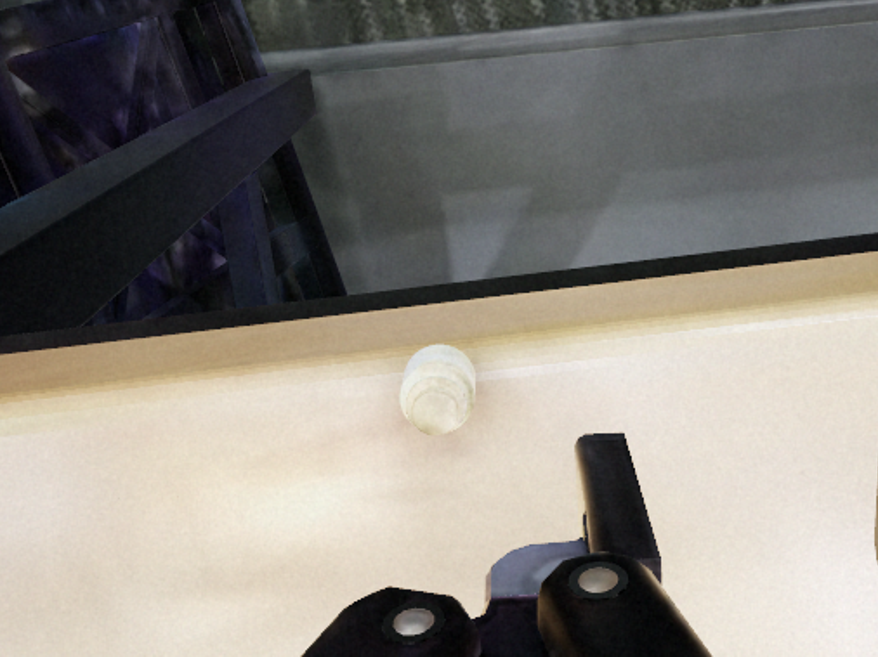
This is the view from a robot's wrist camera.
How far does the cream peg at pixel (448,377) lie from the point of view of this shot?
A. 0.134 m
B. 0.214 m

B

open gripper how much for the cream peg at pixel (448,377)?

0.014 m

